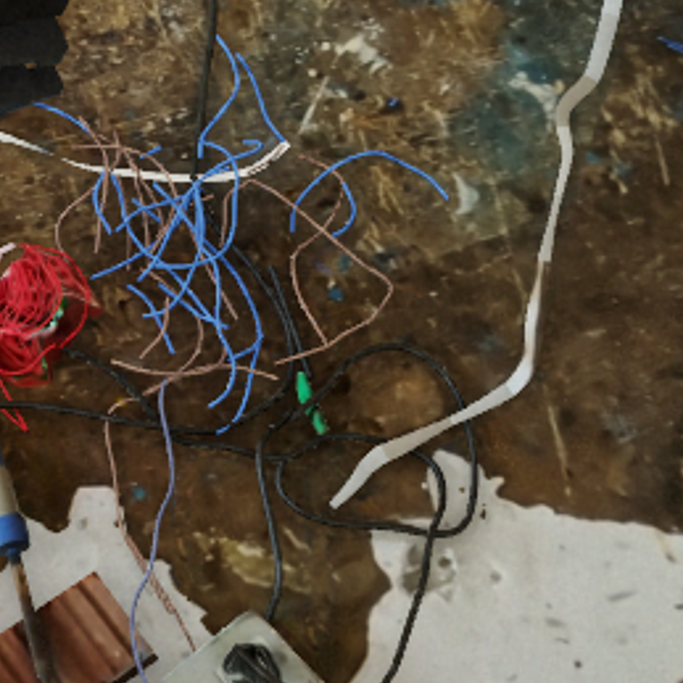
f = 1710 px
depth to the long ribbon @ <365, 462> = 4 feet
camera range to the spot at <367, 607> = 4 feet
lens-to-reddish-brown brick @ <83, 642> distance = 4 feet
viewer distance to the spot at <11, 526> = 4 feet
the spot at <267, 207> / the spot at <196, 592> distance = 1 foot
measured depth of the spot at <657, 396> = 4 feet
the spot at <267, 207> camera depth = 4 feet
